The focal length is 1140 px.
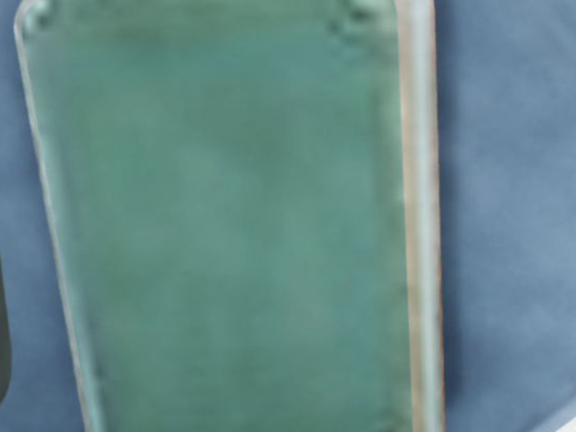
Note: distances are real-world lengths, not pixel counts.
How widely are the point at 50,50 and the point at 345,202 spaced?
59 millimetres

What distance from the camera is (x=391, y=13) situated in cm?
20.0

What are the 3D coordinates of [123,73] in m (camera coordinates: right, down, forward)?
(-0.029, -0.025, 0.206)

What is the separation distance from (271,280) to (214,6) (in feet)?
0.173

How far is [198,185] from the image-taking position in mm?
213

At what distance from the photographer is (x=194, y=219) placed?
21.5cm

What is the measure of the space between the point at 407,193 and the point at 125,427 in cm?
7.5

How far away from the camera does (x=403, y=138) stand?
0.208 m

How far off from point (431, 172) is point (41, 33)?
7.4 cm

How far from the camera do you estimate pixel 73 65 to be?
206mm

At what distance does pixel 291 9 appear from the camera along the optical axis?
7.91 inches

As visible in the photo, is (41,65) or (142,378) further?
(142,378)

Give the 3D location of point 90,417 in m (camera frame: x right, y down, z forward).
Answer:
(-0.040, 0.041, 0.232)

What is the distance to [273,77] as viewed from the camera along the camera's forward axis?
205 mm

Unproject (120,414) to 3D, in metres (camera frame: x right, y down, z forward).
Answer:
(-0.034, 0.040, 0.231)

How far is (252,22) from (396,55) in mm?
26

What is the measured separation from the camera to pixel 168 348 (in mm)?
225

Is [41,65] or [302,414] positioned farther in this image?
[302,414]

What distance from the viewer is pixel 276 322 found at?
222 millimetres

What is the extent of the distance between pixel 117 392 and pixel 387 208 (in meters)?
0.067
